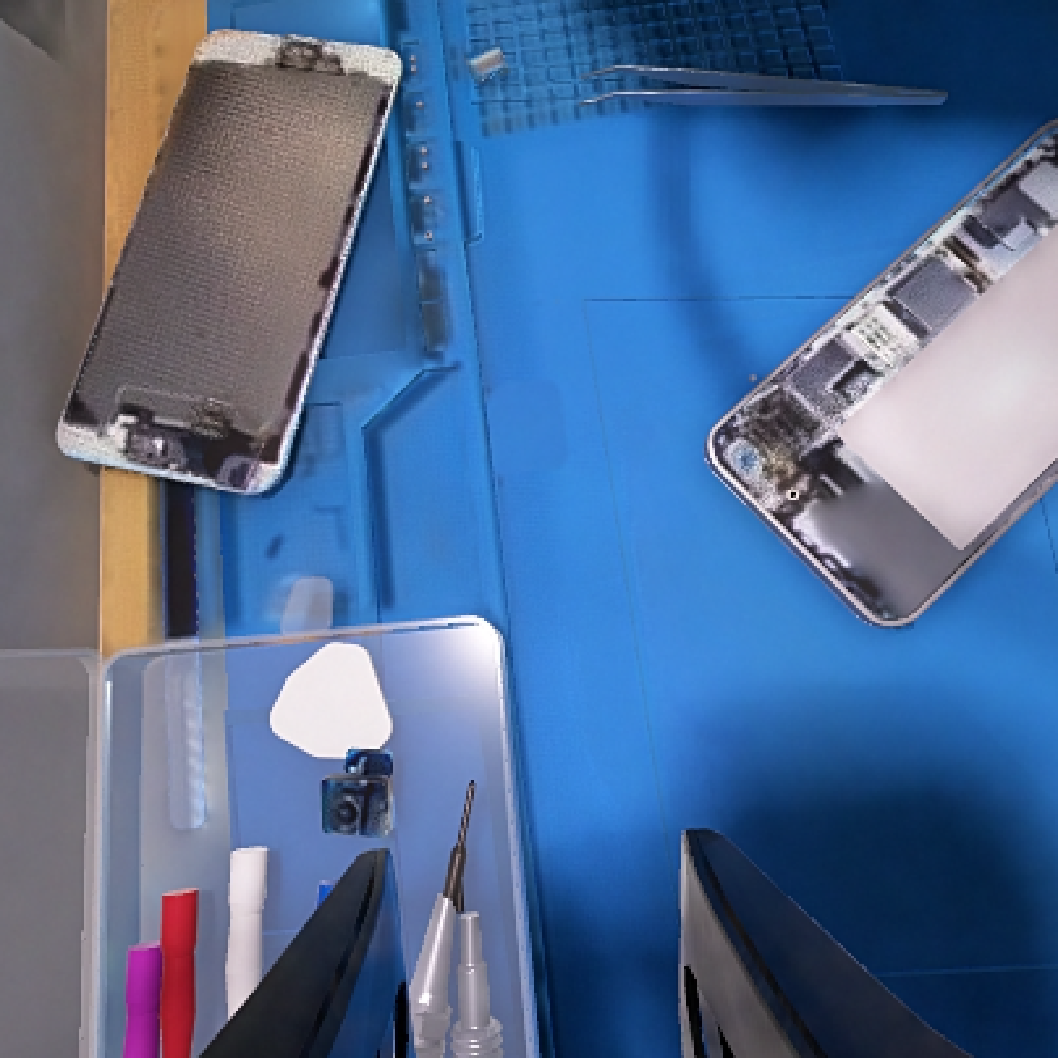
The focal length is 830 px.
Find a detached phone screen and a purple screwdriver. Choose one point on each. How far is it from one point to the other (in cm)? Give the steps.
Detached phone screen: at (276, 208), depth ~ 26.0 cm
Purple screwdriver: at (147, 985), depth ~ 20.1 cm
Difference in the image plane ~ 20.6 cm
Depth difference = 26.0 - 20.1 = 5.9 cm
Total distance = sqrt(difference in the image plane**2 + depth difference**2) = sqrt(20.6**2 + 5.9**2) = 21.4 cm
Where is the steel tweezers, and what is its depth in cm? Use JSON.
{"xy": [849, 92], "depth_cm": 25.3}
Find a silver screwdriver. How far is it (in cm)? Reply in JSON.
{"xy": [430, 988], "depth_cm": 19.4}
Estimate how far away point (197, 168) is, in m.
0.266
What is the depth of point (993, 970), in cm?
20.0
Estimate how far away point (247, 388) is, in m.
0.246
